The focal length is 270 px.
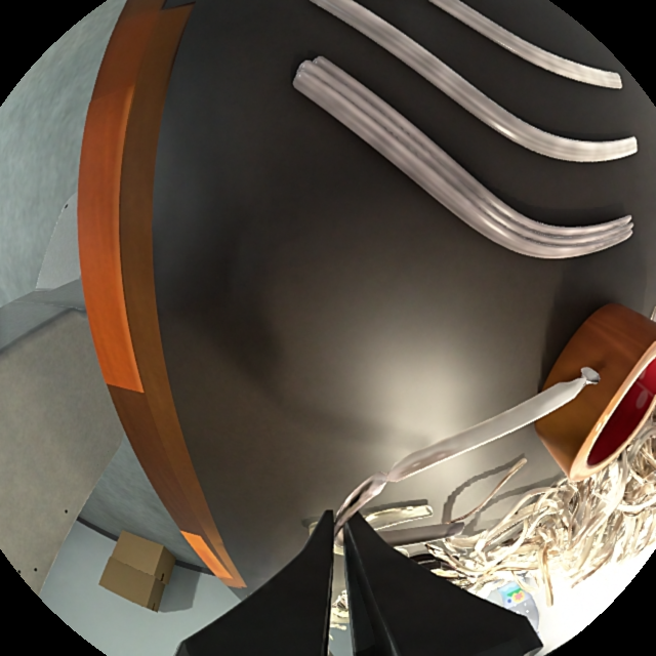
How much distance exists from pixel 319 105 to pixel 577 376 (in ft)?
0.51

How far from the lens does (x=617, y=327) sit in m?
0.08

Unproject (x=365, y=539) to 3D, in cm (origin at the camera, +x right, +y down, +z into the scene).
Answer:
(0.9, 5.2, 5.2)

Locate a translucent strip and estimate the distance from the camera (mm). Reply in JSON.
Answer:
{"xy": [407, 469], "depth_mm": 54}

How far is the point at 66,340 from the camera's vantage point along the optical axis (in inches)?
6.50

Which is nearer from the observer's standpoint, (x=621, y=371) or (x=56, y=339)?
(x=621, y=371)

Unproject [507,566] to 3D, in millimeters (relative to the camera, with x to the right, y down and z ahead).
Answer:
(199, 264, 170)

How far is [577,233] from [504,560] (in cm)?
37.4

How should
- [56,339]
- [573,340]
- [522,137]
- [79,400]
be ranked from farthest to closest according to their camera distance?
1. [79,400]
2. [56,339]
3. [573,340]
4. [522,137]

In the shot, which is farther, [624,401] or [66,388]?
[66,388]

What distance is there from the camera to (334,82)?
59 millimetres

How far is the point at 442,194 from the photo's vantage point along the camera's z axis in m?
0.07

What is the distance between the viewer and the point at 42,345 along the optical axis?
0.14 m

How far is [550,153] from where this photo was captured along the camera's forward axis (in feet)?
0.22

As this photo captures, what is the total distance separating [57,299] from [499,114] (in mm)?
411

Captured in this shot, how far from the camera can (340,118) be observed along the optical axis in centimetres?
6.7

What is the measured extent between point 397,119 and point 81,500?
14.72 inches

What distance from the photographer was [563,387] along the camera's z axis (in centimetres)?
5.3
